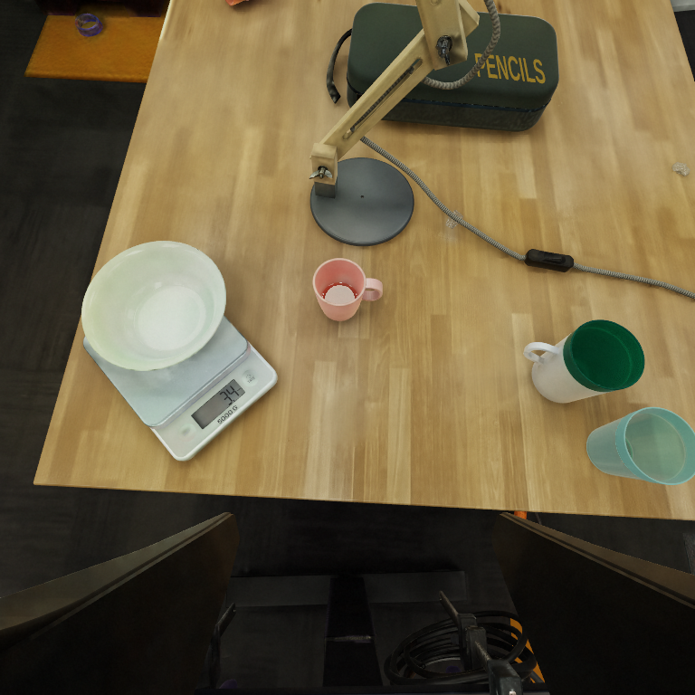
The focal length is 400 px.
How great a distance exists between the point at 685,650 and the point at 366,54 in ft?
2.260

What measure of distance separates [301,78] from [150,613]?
76.5 centimetres

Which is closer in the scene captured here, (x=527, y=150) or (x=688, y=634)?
(x=688, y=634)

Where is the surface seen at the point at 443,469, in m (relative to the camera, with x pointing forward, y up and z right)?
(0.463, -0.142, 0.112)

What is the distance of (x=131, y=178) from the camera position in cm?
58.7

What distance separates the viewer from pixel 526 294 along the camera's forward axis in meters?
0.536

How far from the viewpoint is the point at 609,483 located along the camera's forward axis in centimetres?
46.1

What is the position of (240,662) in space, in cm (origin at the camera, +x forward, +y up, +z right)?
(100.1, -79.3, -27.0)

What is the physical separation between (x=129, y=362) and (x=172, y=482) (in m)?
0.146

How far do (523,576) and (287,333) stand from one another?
0.442 m

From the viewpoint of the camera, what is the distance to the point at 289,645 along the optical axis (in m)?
1.014

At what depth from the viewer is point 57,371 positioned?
123.1 centimetres

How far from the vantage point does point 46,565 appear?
1064mm

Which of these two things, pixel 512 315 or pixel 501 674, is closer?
pixel 501 674

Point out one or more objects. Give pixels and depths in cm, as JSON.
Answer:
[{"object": "white bowl", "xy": [163, 327], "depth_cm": 48.0}, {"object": "turquoise cup", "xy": [654, 435], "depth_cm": 43.8}, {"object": "pink cup", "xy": [332, 284], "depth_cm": 51.8}, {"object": "cord", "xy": [454, 217], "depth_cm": 54.2}, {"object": "desk lamp", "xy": [344, 204], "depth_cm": 56.5}, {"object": "white mug", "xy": [592, 370], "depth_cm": 48.0}]

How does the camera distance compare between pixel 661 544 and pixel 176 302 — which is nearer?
pixel 176 302

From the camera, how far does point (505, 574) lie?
105mm

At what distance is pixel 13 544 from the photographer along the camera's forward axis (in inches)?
42.46
